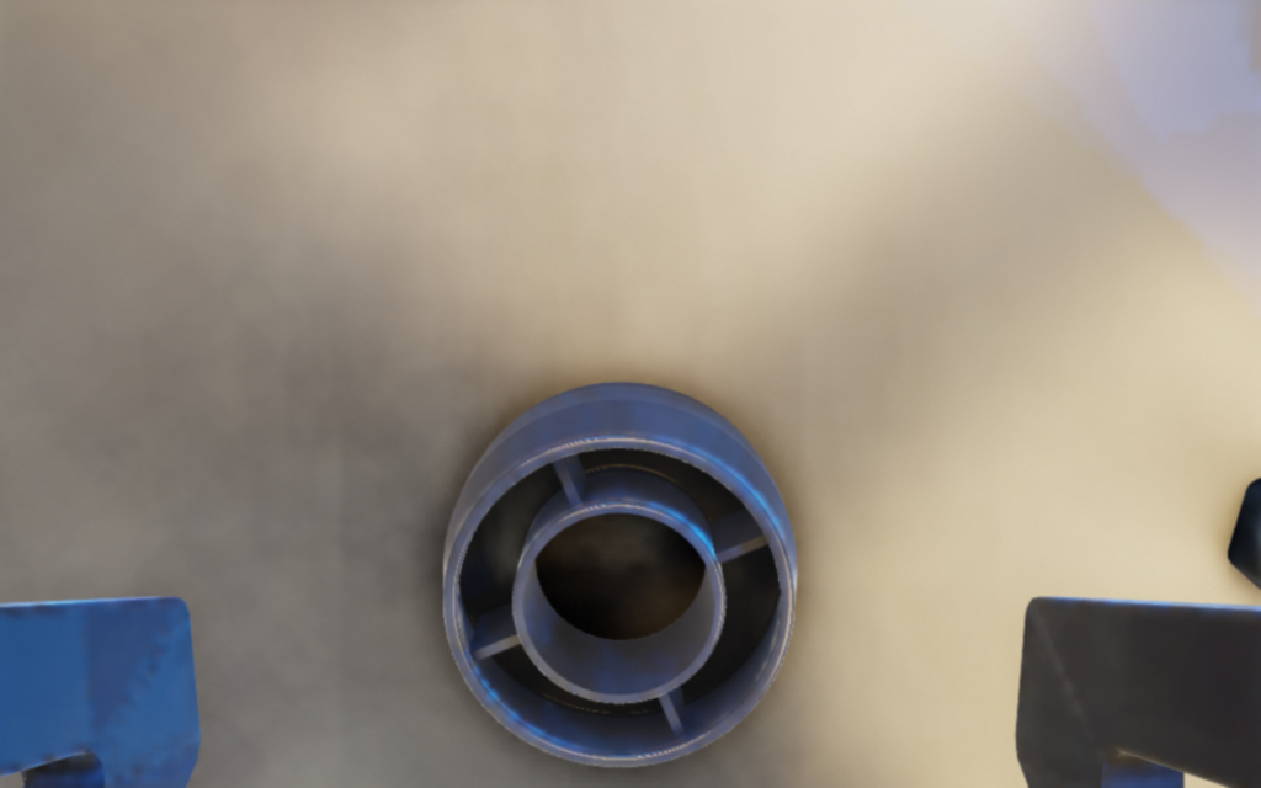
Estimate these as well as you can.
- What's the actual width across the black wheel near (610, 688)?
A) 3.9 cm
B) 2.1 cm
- A
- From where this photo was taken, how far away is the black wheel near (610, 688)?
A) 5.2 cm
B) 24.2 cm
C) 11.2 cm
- C
